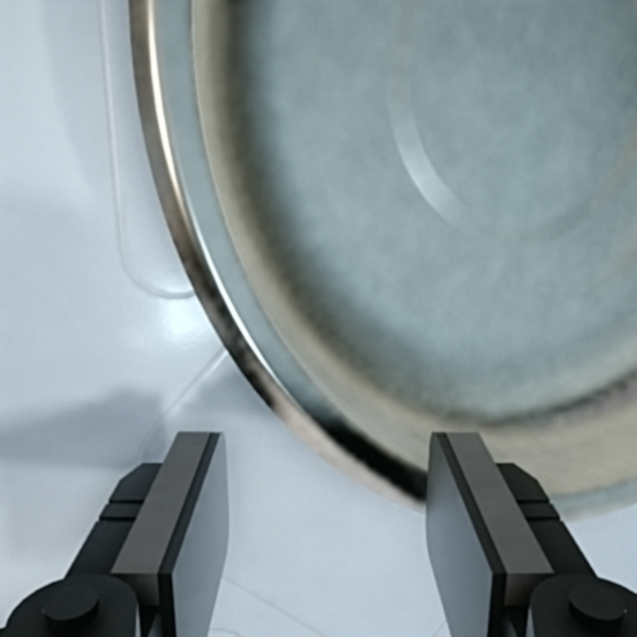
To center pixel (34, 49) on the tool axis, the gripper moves 1.8 inches left and 2.6 inches up.
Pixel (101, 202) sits 2.4 inches from the gripper's fingertips.
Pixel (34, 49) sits 3.2 inches from the gripper's fingertips.
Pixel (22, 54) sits 3.2 inches from the gripper's fingertips.
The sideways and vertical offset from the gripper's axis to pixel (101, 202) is 1.5 inches left and 1.7 inches up.
